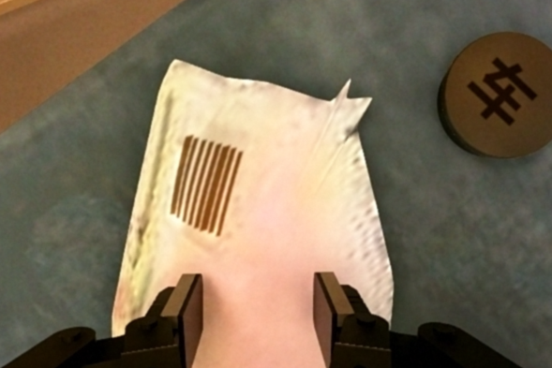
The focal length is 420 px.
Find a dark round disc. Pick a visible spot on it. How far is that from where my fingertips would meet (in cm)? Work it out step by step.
Where the fingertips would meet: at (258, 302), depth ≈ 15.5 cm
Dark round disc: at (516, 99), depth ≈ 17.6 cm
Forward = object depth − fingertip depth = 17.6 − 15.5 = 2.1 cm
Right of the fingertips ≈ 10.7 cm
Down from the fingertips ≈ -8.0 cm
Distance = √(forward² + right² + down²) = √(2.1² + 10.7² + (-8.0)²) = 13.5 cm
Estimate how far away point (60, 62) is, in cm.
93.0
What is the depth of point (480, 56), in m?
0.176
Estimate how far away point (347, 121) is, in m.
0.176
